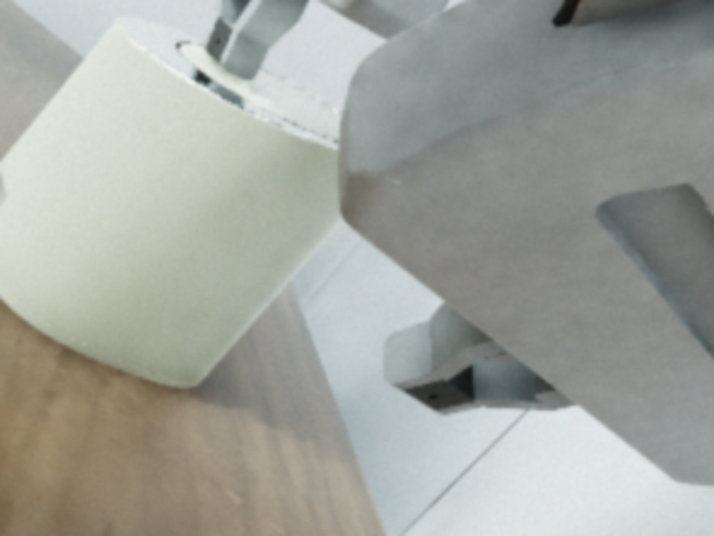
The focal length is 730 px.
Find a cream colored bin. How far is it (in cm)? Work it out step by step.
Position in the image: (247, 191)
Opposite edges: (48, 105), (276, 292)
Size in the image = √((276 - 48)² + (292 - 105)²) = 295 px
Actual size ≈ 13.4 cm
Distance = focal length × actual size / size in the image = 730 × 13.4 / 295 = 33.2 cm
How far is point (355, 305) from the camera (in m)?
0.790
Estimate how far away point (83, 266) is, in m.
0.306
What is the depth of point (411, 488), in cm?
56.2
